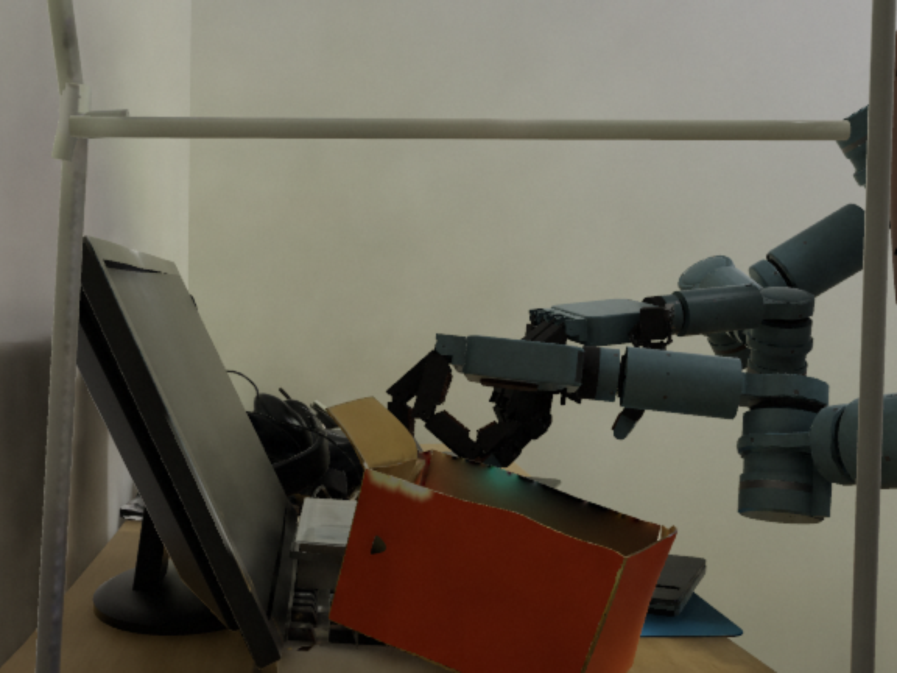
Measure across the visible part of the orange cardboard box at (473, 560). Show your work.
Actual size ≈ 19.3 cm
Edge pixels: (355, 510), (641, 632)
Size in the image = sqrt((641 - 355)^2 + (632 - 510)^2) = 311 px
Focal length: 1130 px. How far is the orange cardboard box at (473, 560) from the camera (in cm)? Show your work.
Distance = focal length * actual size / size in the image = 1130 * 19.3 / 311 = 70.1 cm
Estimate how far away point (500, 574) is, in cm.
67.9
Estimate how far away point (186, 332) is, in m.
0.965
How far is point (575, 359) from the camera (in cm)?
84.5
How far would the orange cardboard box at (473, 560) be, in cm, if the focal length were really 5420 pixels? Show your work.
Distance = focal length * actual size / size in the image = 5420 * 19.3 / 311 = 336.4 cm
